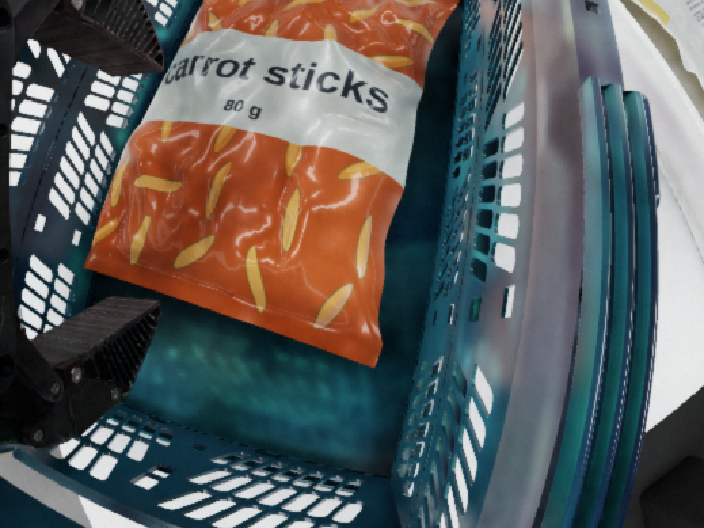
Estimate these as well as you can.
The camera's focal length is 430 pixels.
Along the gripper's forward direction, how far do the fingertips have left to the surface at (299, 42)? Tell me briefly. Answer: The surface at (299, 42): 0.4 in.
Is the surface at (651, 80) located at the right of the gripper, in this picture? Answer: Yes
Relative move from jaws to the surface at (687, 174)? Tell me briefly. Answer: 11.9 in to the right, 0.5 in up and 1.3 in forward, gripper frame.
Give the horizontal offset in the image from the fingertips to the surface at (299, 42). Tell me briefly. Answer: About 2.6 in to the right.
wrist cam: the surface at (651, 80) above or below the jaws' center line, how far
Tell me briefly. Answer: Offset is 2.8 in up.
Please report the distance between the lens and the surface at (651, 80). Tell me briefly. Answer: That's 7.8 in.
